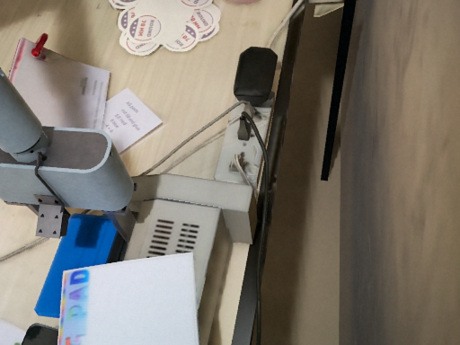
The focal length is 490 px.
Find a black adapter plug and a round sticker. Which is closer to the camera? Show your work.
Black adapter plug: at (248, 89), depth ≈ 73.2 cm
Round sticker: at (138, 29), depth ≈ 88.9 cm
Compare the depths: 73.2 < 88.9
Closer: black adapter plug
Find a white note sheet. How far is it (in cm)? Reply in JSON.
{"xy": [122, 130], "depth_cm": 78.5}
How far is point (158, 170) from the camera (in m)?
0.748
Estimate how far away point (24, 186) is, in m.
0.491
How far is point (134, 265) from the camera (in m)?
0.554
